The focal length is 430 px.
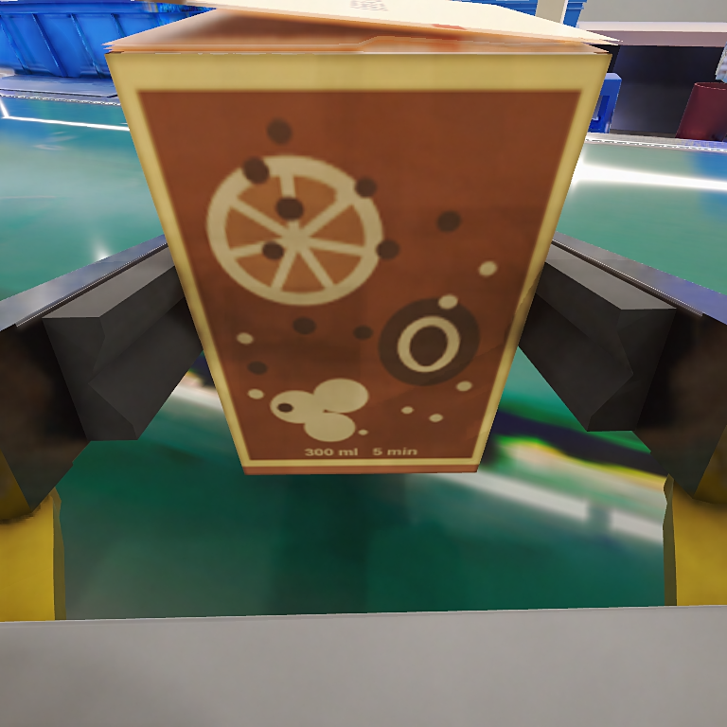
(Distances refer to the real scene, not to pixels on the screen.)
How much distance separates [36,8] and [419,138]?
3.898ft

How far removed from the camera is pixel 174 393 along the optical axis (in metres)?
0.200

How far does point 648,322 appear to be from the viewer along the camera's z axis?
2.29 inches

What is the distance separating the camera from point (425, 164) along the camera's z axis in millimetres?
68

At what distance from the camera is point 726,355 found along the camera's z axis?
0.050 metres

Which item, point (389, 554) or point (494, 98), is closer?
point (494, 98)

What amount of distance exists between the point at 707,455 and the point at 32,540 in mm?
82

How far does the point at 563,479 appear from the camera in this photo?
0.534ft

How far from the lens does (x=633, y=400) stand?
64 millimetres

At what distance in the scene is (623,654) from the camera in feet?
0.059

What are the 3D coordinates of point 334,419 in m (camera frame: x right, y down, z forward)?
(-0.007, 0.015, 0.111)

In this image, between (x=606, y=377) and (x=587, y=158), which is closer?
(x=606, y=377)

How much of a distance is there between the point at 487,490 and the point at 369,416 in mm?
75

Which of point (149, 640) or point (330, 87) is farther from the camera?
point (330, 87)

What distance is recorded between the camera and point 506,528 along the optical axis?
14.8cm

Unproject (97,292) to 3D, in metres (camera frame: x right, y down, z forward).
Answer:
(-0.041, -0.011, 0.065)

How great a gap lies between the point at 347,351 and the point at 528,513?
0.333 feet
